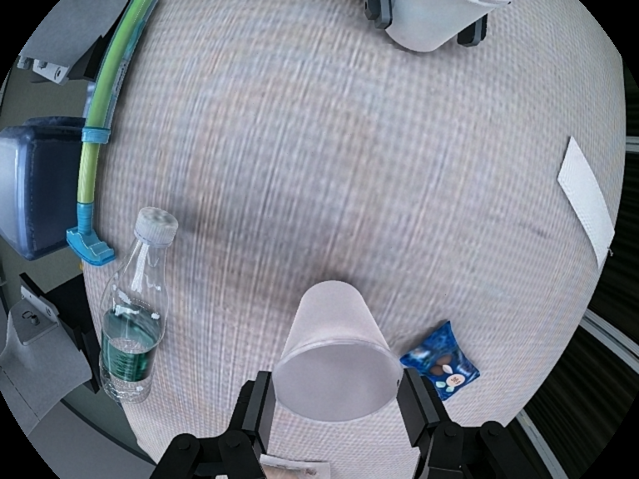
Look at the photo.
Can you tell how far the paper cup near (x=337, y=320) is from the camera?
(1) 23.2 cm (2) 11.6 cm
2
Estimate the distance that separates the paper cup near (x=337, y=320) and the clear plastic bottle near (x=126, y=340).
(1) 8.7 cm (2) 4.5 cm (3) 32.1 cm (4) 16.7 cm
4
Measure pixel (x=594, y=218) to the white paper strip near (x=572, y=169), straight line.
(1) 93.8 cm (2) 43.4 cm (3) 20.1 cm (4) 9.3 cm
4
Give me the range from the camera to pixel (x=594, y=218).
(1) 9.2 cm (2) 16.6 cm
2
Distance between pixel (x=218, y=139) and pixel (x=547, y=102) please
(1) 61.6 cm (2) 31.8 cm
2
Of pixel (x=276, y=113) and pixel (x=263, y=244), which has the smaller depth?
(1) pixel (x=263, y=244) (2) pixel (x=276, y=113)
2
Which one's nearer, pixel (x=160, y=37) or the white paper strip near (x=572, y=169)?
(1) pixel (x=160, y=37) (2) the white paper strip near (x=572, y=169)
1
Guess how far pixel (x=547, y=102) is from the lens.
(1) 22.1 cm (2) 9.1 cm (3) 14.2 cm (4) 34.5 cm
3
